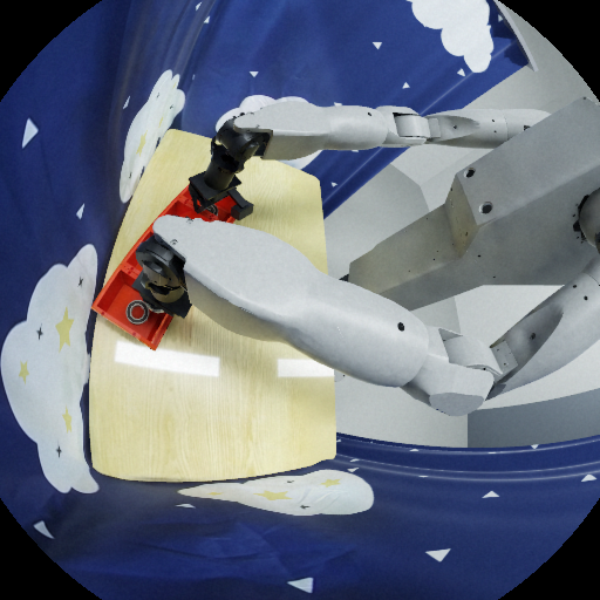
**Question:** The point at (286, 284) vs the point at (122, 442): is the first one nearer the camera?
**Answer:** yes

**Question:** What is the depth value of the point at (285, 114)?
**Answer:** 34.1 centimetres

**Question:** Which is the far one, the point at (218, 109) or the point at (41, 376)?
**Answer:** the point at (218, 109)

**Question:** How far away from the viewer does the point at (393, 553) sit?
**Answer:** 14.3 centimetres

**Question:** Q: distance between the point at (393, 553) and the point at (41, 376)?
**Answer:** 48.0 centimetres

